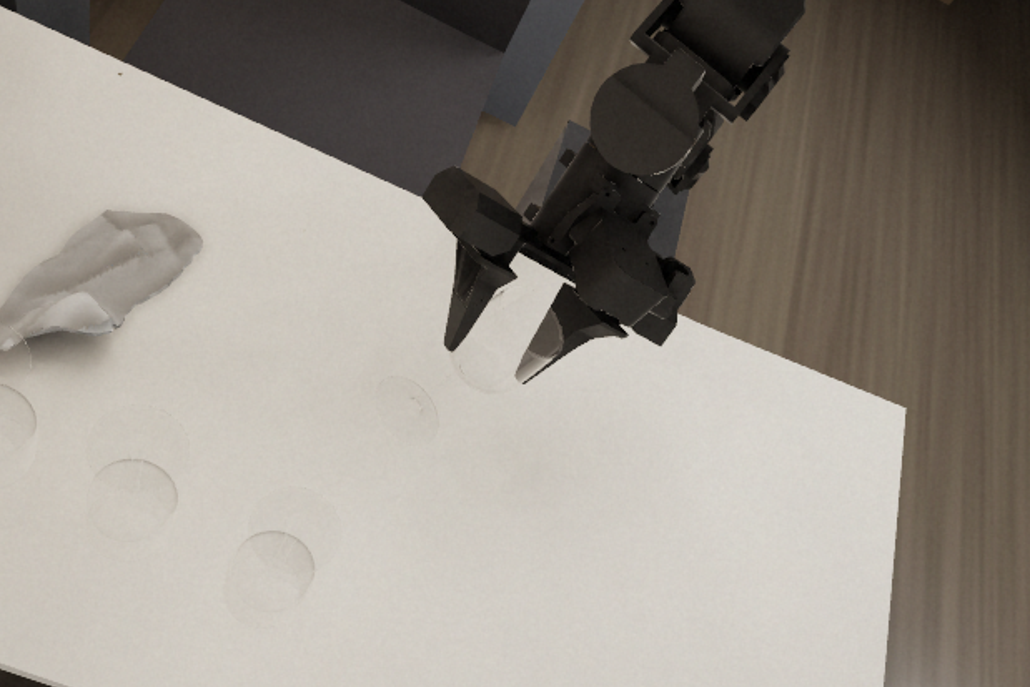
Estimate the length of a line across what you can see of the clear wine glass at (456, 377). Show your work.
True span ≈ 14.2 cm
Endpoints: (389, 429), (550, 307)
Apparent span = sqrt((550 - 389)^2 + (429 - 307)^2) = 202 px
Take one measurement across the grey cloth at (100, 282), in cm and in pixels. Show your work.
True span ≈ 7.1 cm
Endpoints: (66, 242), (126, 314)
Apparent span = sqrt((126 - 66)^2 + (314 - 242)^2) = 94 px
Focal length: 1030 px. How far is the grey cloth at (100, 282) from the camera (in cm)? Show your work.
Depth = focal length * true span / apparent span = 1030 * 7.1 / 94 = 77.8 cm
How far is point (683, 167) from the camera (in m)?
0.873
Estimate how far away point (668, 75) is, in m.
0.532
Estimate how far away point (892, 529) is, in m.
0.949
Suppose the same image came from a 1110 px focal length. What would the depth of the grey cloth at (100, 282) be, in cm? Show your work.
Depth = focal length * true span / apparent span = 1110 * 7.1 / 94 = 83.8 cm
